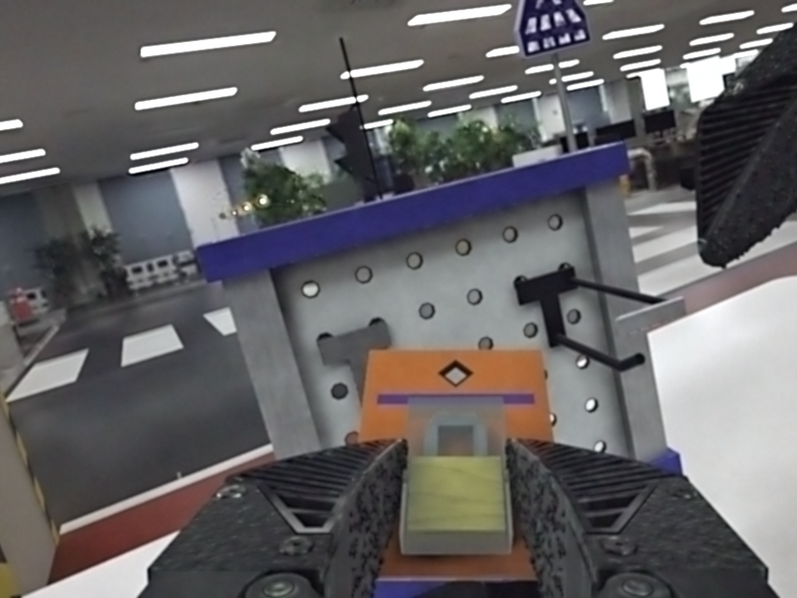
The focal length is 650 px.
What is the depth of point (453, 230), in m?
0.309
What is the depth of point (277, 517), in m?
0.104
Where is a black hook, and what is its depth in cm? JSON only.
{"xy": [566, 282], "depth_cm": 32.8}
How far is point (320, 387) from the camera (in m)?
0.300
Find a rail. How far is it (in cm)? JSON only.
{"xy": [533, 177], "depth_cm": 30.6}
